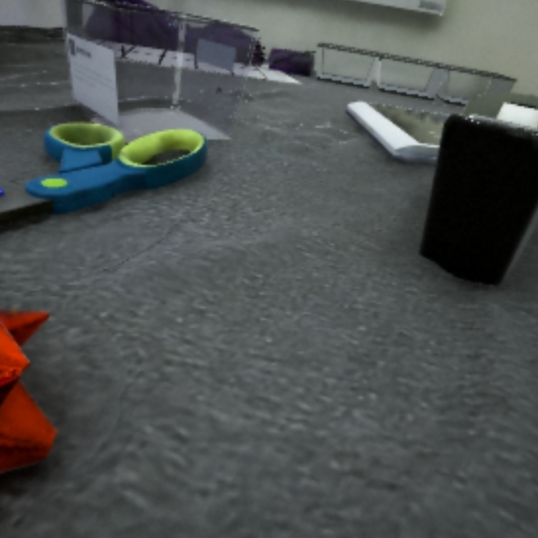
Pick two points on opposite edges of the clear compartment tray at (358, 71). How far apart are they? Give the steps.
Actual size ~ 5.8 cm
Edges: (411, 96), (417, 59)
Apparent size = sqrt((417 - 411)**2 + (96 - 59)**2) = 37 px
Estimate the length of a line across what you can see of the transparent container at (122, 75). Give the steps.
Actual size ~ 11.6 cm
Edges: (68, 63), (243, 91)
Apparent size = sqrt((243 - 68)**2 + (91 - 63)**2) = 177 px
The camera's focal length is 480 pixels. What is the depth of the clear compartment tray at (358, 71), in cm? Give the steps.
Distance = focal length * actual size / apparent size = 480 * 5.8 / 37 = 75.2 cm
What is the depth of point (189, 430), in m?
0.105
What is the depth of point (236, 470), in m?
0.099
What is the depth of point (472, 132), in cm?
17.1
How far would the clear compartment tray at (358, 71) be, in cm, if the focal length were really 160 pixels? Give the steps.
Distance = focal length * actual size / apparent size = 160 * 5.8 / 37 = 25.1 cm
